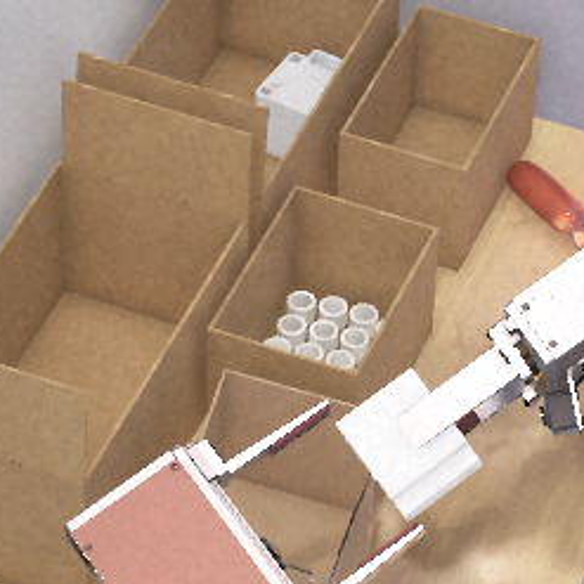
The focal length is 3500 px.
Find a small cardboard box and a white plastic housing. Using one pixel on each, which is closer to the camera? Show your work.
Small cardboard box: pixel (462, 131), depth ≈ 268.8 cm
White plastic housing: pixel (400, 476), depth ≈ 204.4 cm
Comparison: 204.4 < 268.8
Closer: white plastic housing
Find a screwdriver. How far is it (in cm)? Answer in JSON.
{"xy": [570, 216], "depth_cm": 260.3}
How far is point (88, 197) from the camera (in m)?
2.466
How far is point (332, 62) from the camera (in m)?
2.656
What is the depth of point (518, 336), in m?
2.025
